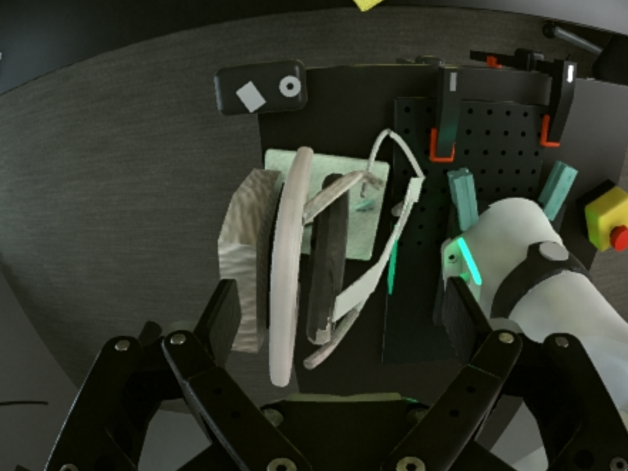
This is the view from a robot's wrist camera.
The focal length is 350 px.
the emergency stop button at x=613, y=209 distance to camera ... 36 cm.
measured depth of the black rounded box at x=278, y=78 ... 34 cm.
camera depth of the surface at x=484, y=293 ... 36 cm.
